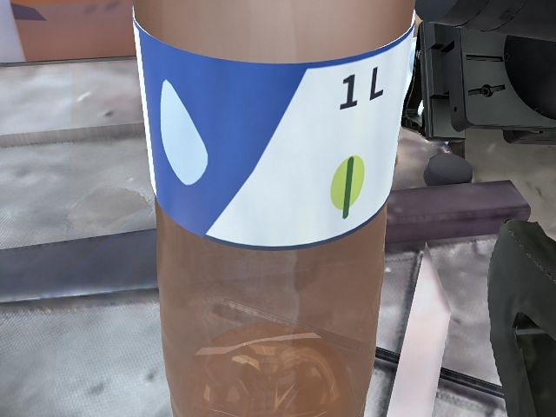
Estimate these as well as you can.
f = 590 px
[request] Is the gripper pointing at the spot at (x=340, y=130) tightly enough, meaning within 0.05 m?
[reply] yes
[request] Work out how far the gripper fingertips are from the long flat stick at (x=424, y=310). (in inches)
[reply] about 9.1 in
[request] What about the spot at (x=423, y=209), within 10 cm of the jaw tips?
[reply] no
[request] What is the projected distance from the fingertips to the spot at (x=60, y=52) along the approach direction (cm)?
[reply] about 34.6 cm
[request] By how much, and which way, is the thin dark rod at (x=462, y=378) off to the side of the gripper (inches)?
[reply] right by 3.9 in
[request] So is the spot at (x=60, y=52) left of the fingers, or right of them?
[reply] left
